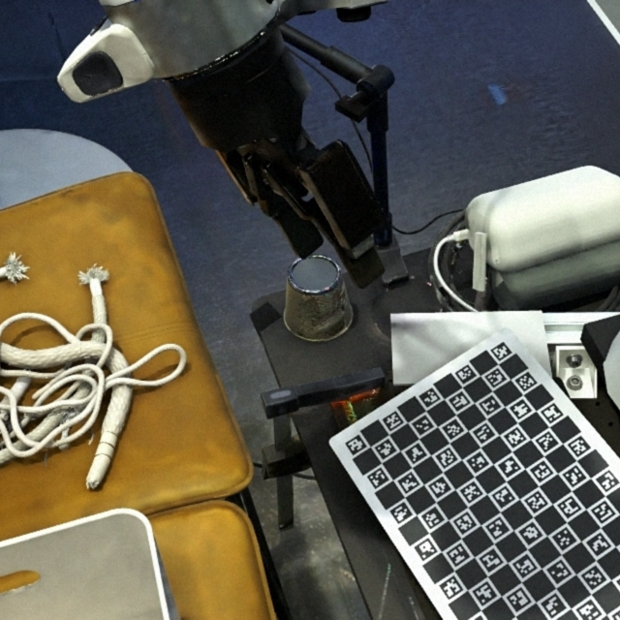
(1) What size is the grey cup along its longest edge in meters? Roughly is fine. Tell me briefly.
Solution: Probably 0.09 m.
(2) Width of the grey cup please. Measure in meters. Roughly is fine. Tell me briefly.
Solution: About 0.06 m.
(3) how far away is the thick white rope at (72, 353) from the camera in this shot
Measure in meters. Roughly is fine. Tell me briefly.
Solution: Maybe 1.05 m.
